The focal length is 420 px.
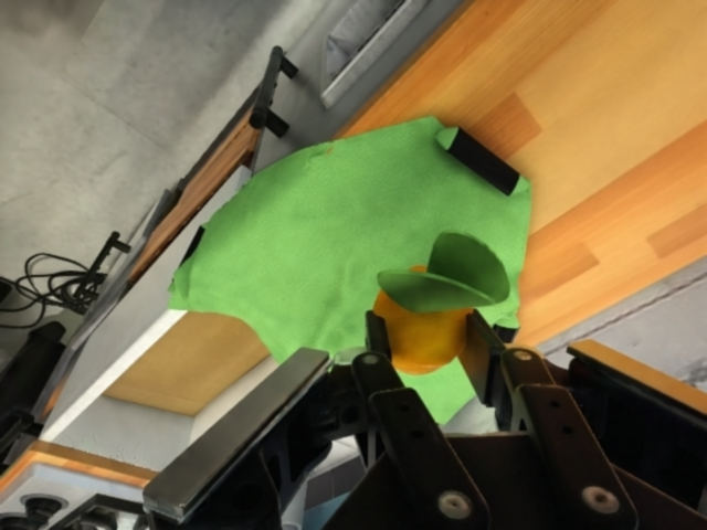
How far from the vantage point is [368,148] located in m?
0.226

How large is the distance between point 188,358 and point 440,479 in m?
0.466

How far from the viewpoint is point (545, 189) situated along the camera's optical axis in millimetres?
251

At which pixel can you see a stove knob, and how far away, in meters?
[38, 516], 0.477 meters

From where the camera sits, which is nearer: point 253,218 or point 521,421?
point 521,421

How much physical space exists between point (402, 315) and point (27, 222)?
1.066m

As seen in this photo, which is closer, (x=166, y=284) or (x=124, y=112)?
(x=166, y=284)

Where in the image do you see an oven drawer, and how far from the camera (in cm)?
(134, 250), 73.5 cm

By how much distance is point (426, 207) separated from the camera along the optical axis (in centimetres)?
24.7

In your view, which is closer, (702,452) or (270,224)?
(702,452)

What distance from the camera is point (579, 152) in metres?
0.236

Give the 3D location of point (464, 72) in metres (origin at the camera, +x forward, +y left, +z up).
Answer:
(0.204, -0.054, 0.094)

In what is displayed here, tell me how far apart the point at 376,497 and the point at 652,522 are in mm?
49

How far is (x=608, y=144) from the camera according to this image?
0.765ft

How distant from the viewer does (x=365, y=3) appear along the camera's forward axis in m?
0.407

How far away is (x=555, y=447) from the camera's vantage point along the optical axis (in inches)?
3.31

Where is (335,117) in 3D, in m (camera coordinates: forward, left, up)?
(0.295, 0.013, 0.104)

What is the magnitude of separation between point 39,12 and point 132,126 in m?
0.204

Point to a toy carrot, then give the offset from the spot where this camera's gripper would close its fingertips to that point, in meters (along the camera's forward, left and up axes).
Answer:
(431, 338), offset (-0.016, -0.002, -0.001)

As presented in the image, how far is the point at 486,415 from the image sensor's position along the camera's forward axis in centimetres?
35.6
